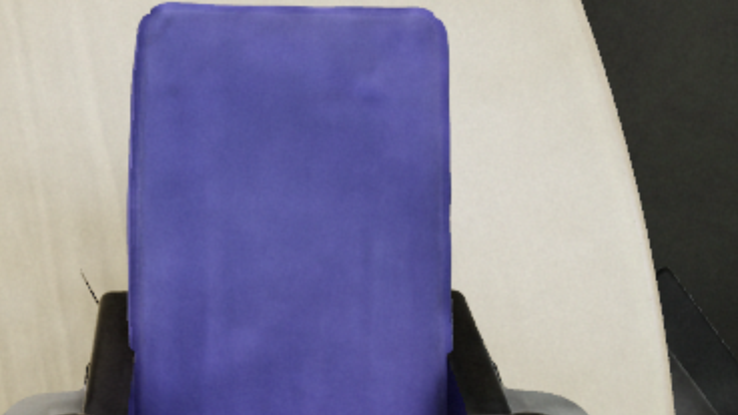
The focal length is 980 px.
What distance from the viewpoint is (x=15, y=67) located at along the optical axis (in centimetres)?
26.7

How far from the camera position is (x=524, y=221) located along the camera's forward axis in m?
0.281

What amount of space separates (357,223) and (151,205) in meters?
0.032

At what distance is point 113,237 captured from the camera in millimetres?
265

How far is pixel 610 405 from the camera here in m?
0.278

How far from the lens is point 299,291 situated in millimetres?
148

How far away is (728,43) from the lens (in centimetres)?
107.4

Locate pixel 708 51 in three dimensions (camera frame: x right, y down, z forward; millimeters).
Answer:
(337, -155, 1070)

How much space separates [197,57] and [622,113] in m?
0.945

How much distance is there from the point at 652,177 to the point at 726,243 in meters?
0.099

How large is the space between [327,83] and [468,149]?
0.132 m

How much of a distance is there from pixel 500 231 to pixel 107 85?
0.383 feet

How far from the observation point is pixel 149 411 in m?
0.141

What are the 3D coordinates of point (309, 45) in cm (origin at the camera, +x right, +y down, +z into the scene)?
(-0.9, -2.5, 15.4)

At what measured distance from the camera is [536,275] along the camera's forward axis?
28.0 cm

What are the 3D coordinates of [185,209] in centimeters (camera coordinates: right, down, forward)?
(-2.8, 0.0, 14.7)

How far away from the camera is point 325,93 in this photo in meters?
0.153

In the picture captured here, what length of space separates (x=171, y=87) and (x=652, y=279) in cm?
17.6
